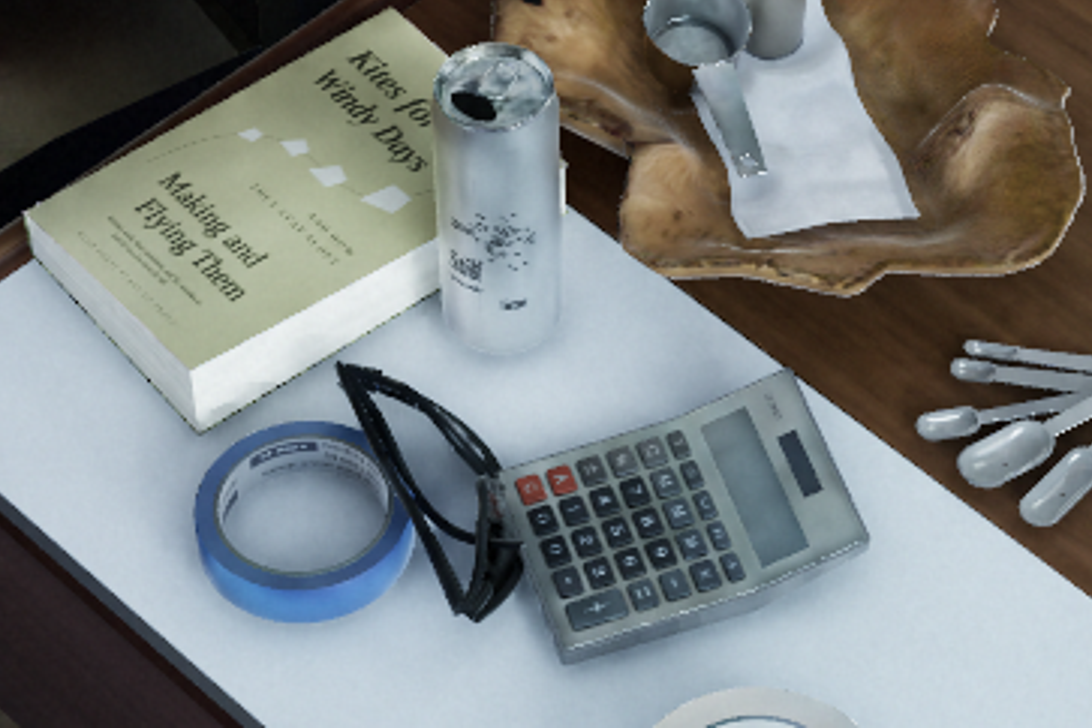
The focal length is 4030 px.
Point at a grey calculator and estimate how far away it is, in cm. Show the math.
Position in the image: (702, 549)
Endpoints: (526, 577), (835, 465)
Apparent size = √((835 − 526)² + (577 − 465)²) = 329 px
Actual size ≈ 14.4 cm
Depth = focal length × actual size / apparent size = 4030 × 14.4 / 329 = 176.4 cm
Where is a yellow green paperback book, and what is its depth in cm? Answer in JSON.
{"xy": [278, 278], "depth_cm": 182.2}
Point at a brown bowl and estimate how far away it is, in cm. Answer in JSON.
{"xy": [675, 209], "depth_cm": 185.8}
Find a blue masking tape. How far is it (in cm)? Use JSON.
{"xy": [257, 585], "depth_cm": 172.3}
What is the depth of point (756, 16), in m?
1.939
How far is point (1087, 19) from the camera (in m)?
2.011
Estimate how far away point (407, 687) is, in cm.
171.8
